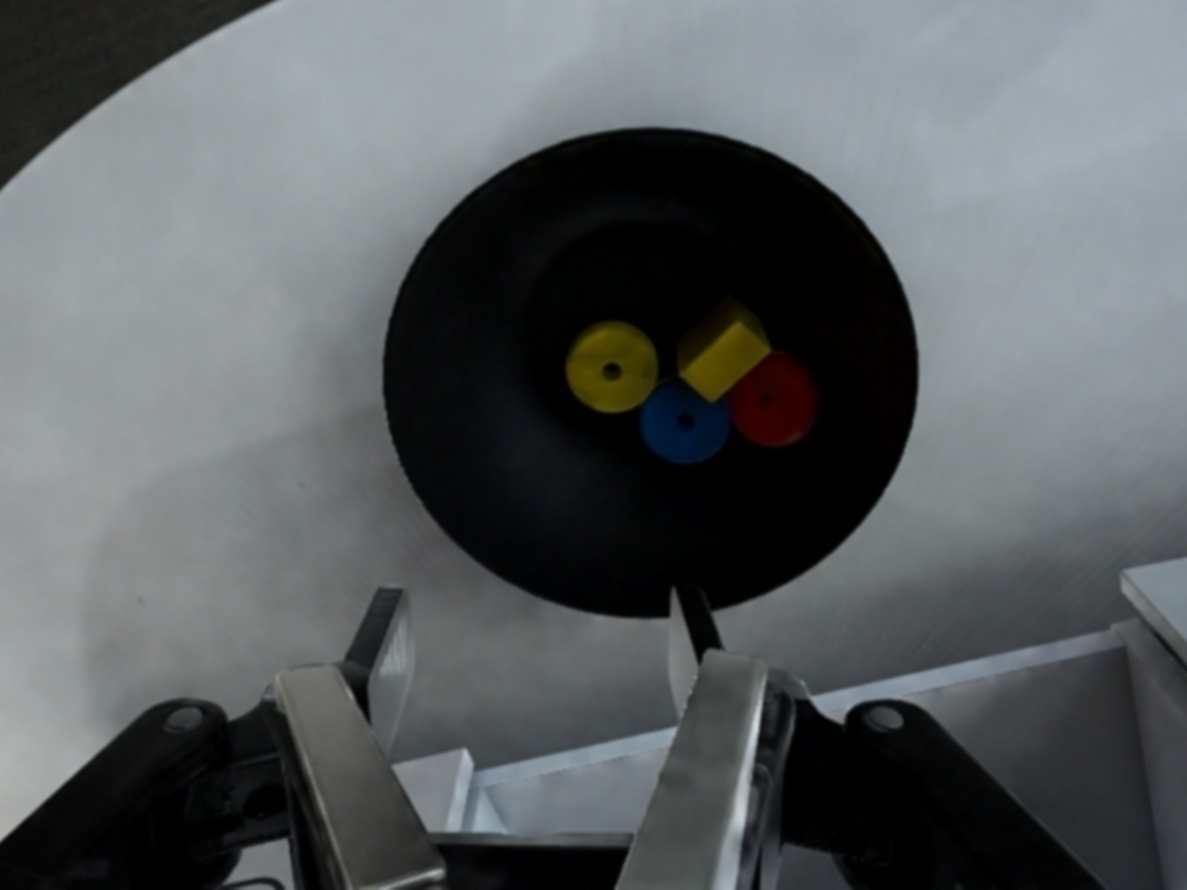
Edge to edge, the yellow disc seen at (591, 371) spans 3.5 centimeters.
